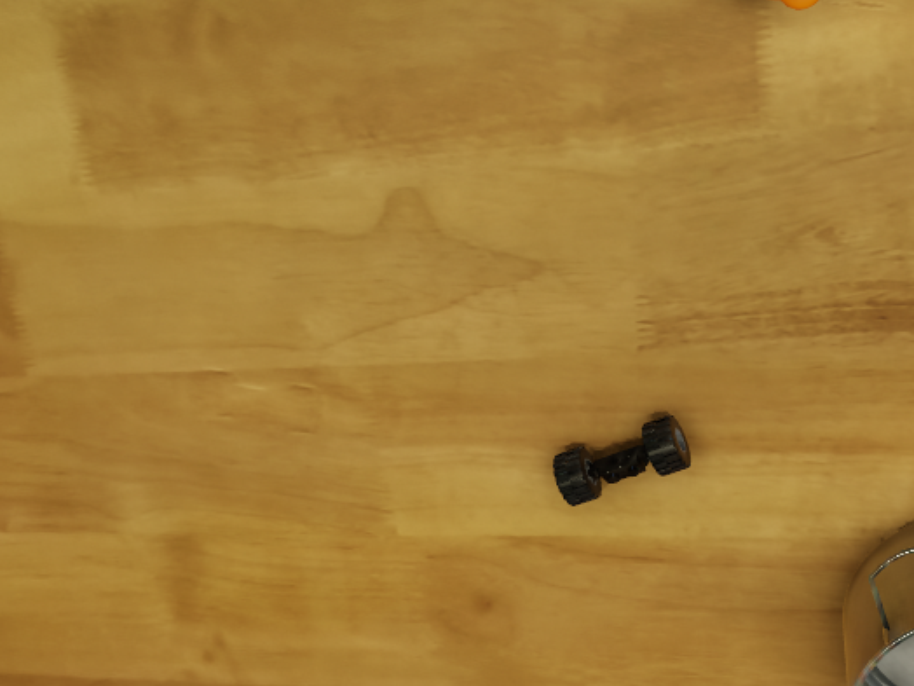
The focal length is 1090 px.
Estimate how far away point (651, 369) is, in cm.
41.2
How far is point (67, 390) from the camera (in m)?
0.48
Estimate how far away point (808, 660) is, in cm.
43.3
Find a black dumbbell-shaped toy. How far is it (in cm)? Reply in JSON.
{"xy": [581, 468], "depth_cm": 41.1}
